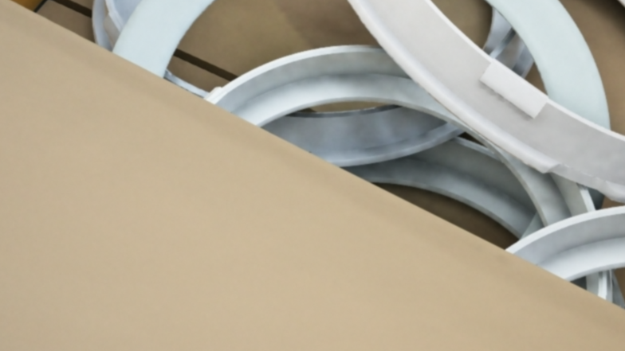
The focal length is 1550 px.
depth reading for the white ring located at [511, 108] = 24 cm
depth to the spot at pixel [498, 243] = 27 cm
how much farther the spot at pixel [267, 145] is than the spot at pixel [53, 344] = 3 cm
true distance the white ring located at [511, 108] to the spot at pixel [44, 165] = 12 cm
